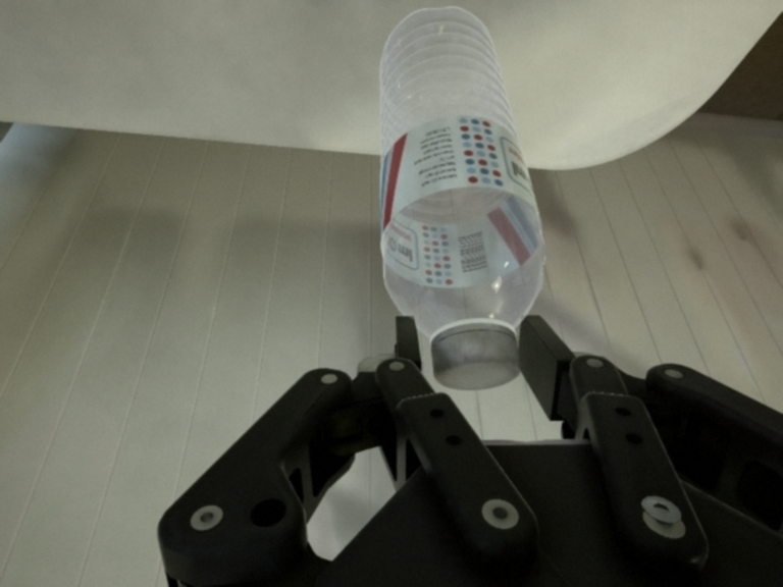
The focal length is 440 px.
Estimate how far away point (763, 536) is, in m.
0.072
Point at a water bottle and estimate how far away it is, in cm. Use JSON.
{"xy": [454, 262], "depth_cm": 14.4}
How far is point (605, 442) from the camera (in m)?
0.085
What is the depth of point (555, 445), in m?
0.094
